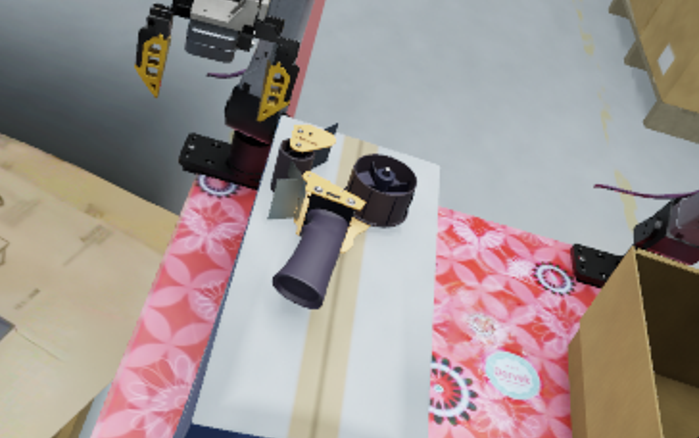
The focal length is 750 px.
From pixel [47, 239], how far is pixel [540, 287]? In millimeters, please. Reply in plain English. I get 1059 millimetres.
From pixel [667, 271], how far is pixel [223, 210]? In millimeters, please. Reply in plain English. I get 583 millimetres.
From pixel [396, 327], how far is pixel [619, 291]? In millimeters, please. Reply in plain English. I get 334 millimetres.
